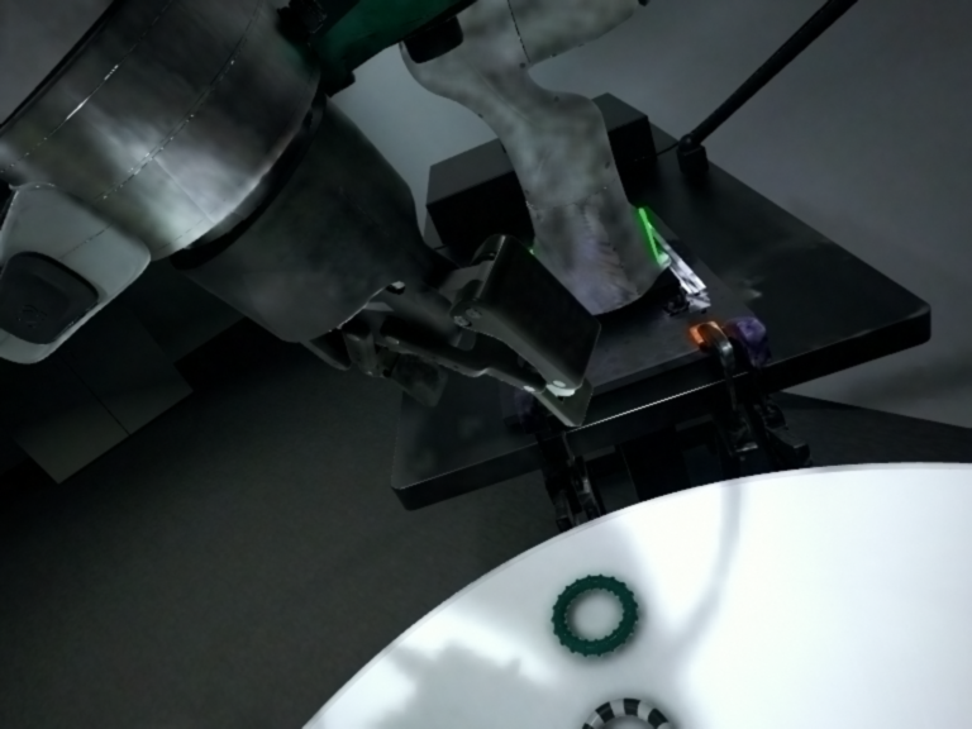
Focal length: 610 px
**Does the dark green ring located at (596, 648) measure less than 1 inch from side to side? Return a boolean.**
False

